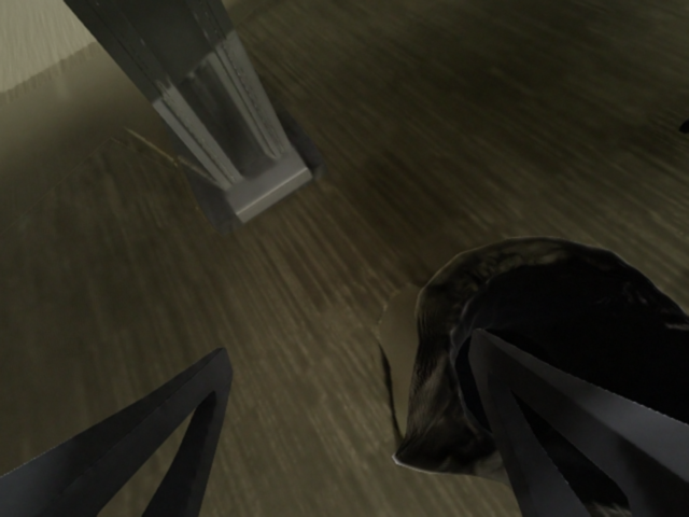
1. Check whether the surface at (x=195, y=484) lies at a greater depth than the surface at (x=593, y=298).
no
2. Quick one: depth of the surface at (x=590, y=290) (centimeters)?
32.0 cm
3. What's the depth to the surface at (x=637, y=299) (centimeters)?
29.5 cm
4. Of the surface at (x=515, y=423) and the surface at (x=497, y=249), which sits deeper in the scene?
the surface at (x=497, y=249)
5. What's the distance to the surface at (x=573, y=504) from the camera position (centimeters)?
7.9 cm
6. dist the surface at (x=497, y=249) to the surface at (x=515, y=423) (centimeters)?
27.3 cm
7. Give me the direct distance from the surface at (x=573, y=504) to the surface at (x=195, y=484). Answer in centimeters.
10.1 cm
